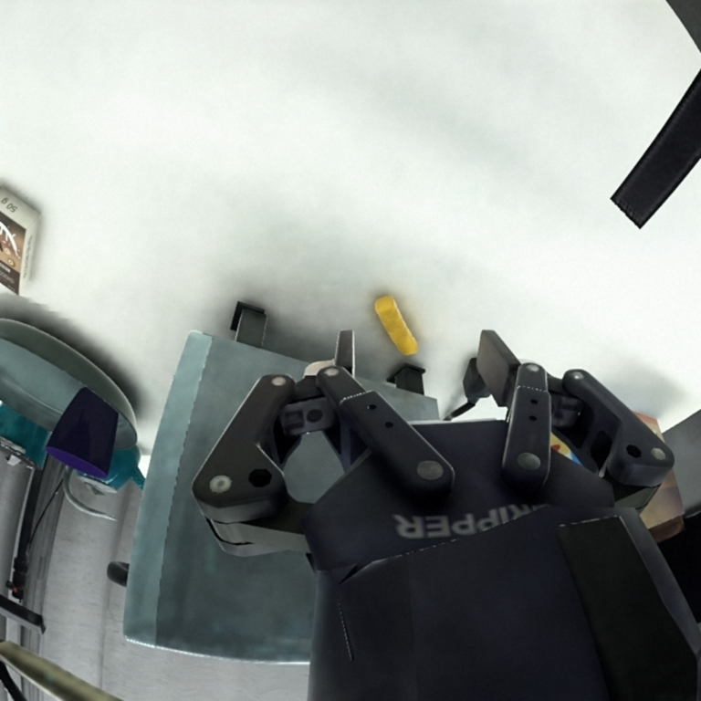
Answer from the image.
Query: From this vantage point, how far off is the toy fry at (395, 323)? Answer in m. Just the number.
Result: 0.218
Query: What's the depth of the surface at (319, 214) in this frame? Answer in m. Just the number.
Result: 0.168
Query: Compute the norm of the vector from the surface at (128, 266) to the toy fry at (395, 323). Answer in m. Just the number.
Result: 0.180
